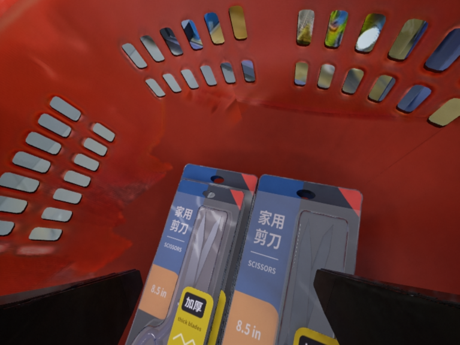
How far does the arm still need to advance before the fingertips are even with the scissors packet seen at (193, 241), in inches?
The scissors packet seen at (193, 241) is 3.5 inches ahead.

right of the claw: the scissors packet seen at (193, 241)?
No

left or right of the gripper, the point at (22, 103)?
Left, I think.

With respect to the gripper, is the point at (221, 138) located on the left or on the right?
Left, no doubt.

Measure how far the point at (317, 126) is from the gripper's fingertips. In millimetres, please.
That's about 168 millimetres.

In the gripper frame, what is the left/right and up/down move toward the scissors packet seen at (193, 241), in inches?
Aligning the claw with the scissors packet seen at (193, 241) in the gripper's own frame takes 1.4 inches to the left and 2.5 inches down.

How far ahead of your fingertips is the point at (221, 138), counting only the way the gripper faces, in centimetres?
Something like 20.2 centimetres.

